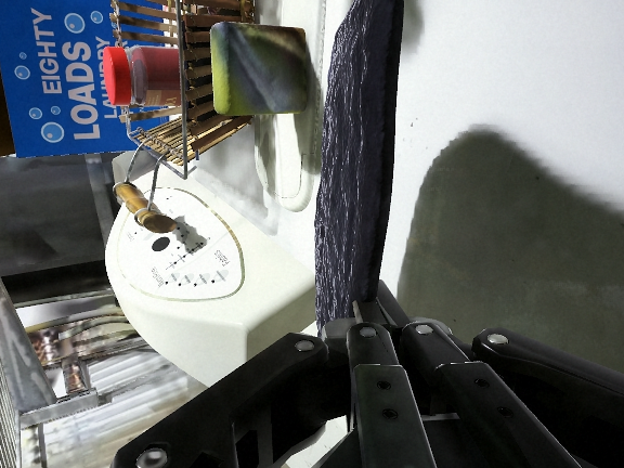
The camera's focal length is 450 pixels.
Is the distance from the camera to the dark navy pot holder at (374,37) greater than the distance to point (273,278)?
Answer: No.
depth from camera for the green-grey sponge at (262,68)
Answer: The green-grey sponge at (262,68) has a depth from the camera of 14.3 inches.
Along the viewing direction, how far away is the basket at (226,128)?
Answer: The range from the camera to the basket at (226,128) is 18.1 inches.
